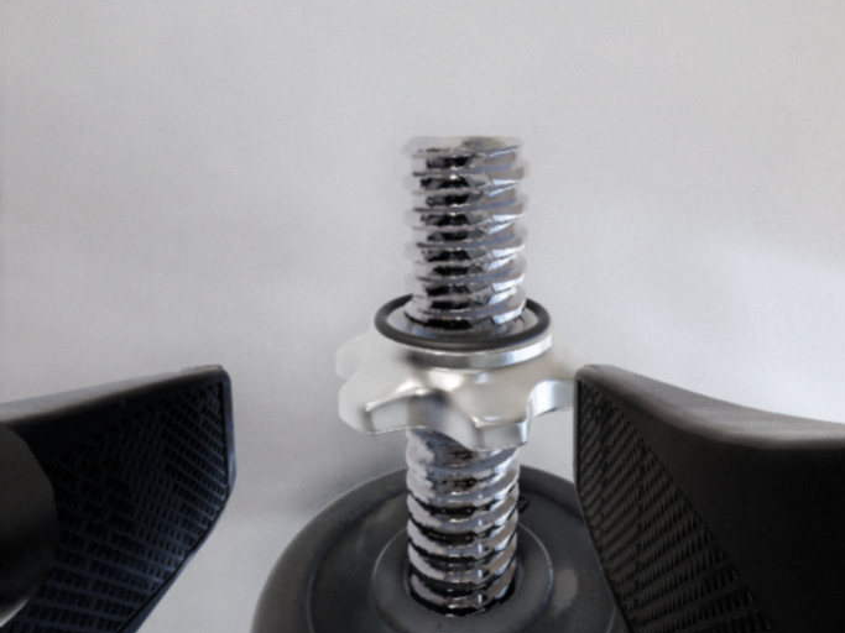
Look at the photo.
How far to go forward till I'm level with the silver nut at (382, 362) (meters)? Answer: 0.009 m
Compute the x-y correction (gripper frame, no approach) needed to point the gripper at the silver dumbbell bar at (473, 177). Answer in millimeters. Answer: 11 mm right and 41 mm up
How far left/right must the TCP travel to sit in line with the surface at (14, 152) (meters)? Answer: 0.083 m left
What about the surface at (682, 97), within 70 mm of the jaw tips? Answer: No
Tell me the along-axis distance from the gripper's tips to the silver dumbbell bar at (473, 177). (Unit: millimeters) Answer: 6 mm
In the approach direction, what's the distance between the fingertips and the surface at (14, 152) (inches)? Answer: 1.1 in
